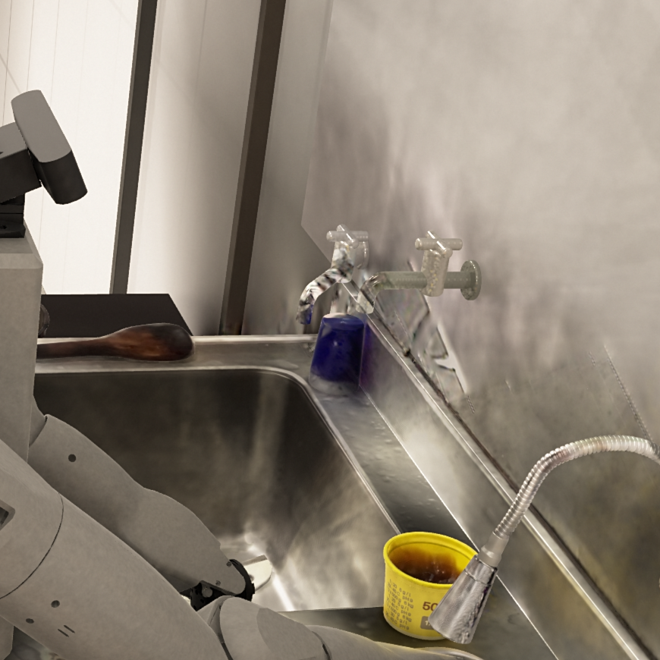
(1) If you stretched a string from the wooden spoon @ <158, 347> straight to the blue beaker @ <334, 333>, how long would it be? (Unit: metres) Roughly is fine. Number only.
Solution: 0.3
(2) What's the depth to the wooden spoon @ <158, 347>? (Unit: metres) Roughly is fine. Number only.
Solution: 2.7
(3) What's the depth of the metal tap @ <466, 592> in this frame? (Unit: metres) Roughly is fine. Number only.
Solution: 1.7
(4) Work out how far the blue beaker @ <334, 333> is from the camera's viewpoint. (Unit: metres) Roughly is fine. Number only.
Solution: 2.7
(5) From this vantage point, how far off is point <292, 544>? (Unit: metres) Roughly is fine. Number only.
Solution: 2.8
